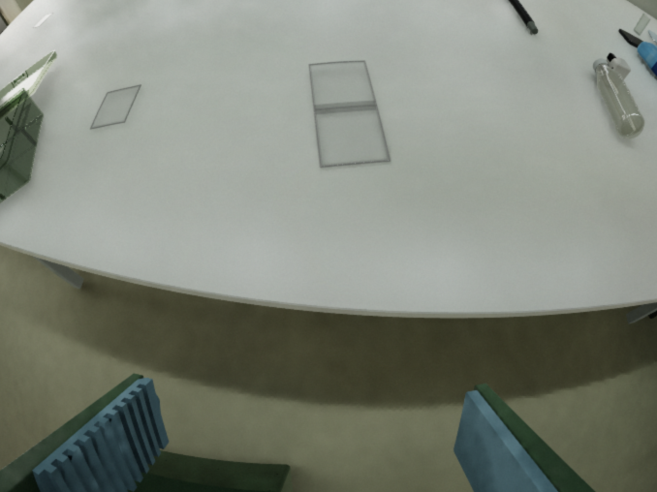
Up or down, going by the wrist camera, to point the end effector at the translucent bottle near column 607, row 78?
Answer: Up
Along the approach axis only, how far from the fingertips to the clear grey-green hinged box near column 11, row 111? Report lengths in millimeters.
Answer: About 154 millimeters
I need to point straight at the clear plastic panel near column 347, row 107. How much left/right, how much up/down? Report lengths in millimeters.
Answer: Right: 19 millimeters; up: 139 millimeters
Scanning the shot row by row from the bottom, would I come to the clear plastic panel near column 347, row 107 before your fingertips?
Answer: No
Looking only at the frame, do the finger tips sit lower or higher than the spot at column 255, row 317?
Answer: Lower
